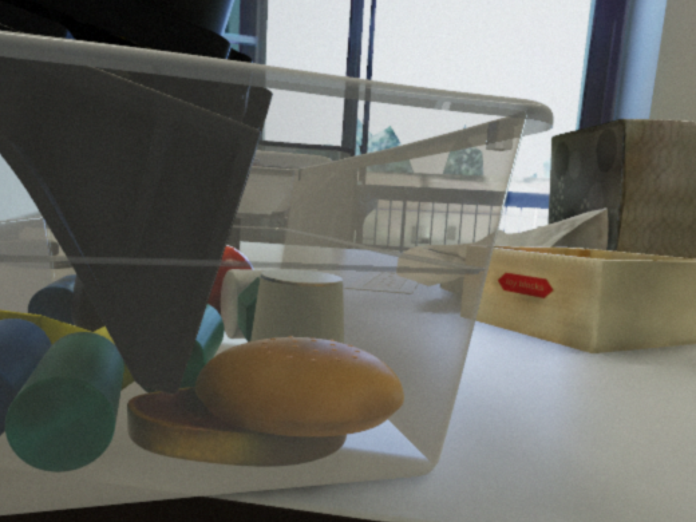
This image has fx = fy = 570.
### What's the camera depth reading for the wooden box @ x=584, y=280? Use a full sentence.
Along the camera's viewing axis, the wooden box @ x=584, y=280 is 15 inches out.

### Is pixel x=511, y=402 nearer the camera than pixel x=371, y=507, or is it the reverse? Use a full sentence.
Between pixel x=371, y=507 and pixel x=511, y=402, the nearer to the camera turns out to be pixel x=371, y=507.

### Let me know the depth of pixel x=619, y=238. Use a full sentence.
The depth of pixel x=619, y=238 is 22 inches.

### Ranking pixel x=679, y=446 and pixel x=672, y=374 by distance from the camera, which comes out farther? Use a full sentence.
Between pixel x=679, y=446 and pixel x=672, y=374, the more distant from the lens is pixel x=672, y=374.

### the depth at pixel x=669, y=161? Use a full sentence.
Looking through the camera, pixel x=669, y=161 is about 22 inches away.

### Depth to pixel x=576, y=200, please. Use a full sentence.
The depth of pixel x=576, y=200 is 24 inches.

